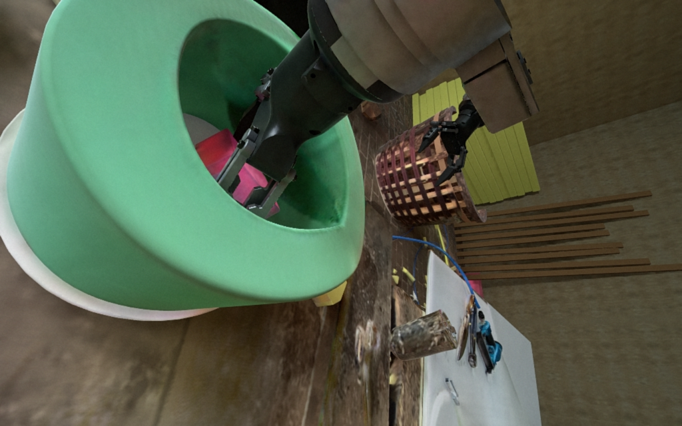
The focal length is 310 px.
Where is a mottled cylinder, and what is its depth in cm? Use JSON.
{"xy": [425, 342], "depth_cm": 62.6}
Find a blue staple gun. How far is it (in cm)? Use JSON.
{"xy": [490, 349], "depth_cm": 114.8}
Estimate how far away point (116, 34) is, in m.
0.137
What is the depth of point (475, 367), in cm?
99.2
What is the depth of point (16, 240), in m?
0.195
